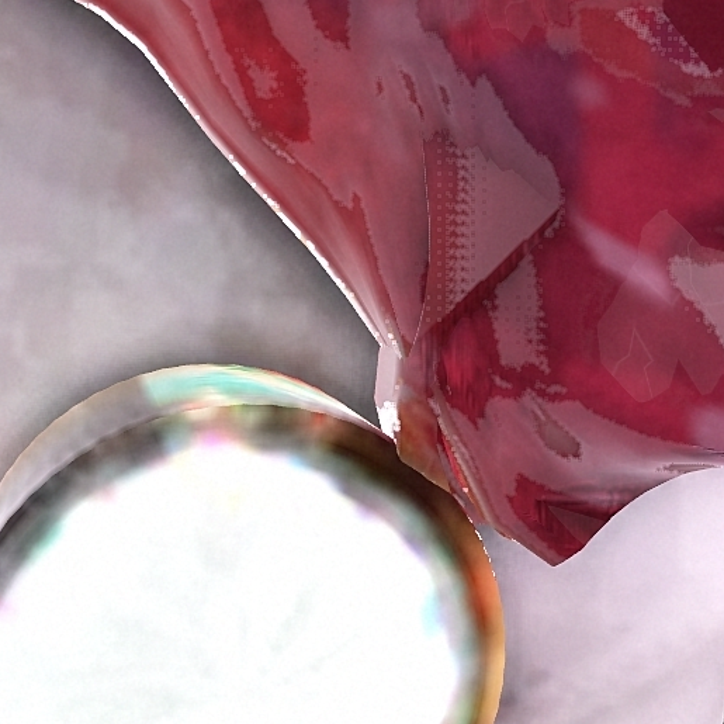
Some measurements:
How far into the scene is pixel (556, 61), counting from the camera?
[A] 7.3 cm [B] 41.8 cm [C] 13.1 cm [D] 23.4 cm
A

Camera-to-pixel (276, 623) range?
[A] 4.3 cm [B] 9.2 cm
B

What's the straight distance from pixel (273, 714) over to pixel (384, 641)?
1.1 cm.

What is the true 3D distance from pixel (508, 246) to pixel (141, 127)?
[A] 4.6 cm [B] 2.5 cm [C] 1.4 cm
A

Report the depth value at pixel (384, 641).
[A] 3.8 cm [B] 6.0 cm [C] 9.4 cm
C

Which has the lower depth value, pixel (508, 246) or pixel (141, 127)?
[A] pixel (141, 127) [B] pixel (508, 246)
B

